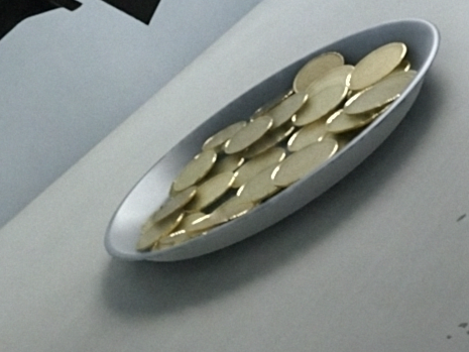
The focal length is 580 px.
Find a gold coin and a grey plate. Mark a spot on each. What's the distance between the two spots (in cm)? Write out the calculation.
Gold coin: pixel (385, 55), depth ≈ 30.5 cm
Grey plate: pixel (118, 236), depth ≈ 33.3 cm
Gap across the image ≈ 17.1 cm
Depth gap = 33.3 − 30.5 = 2.8 cm
Distance = √(gap across the image² + depth gap²) = √(17.1² + 2.8²) = 17.3 cm
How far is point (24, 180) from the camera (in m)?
0.753
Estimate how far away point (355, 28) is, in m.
0.432
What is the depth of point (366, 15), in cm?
44.2
